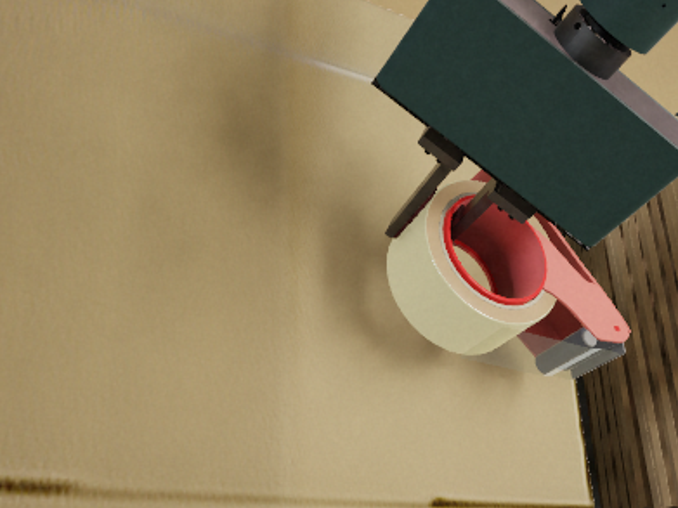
Seen from the camera, the point at x=602, y=477 lies at a depth of 66 centimetres.
The real-world distance between the point at x=224, y=500 and the point at x=621, y=149 is approximately 27 centimetres.
The Euclidean distance from the point at x=238, y=458 to the point at x=602, y=477 measures 41 centimetres.
The camera is separated from the point at x=668, y=250 by 63 centimetres.
A straight line from the point at x=581, y=460 to the point at x=177, y=241 would be 31 centimetres long.
The scene depth at the point at x=238, y=458 is 40 centimetres.
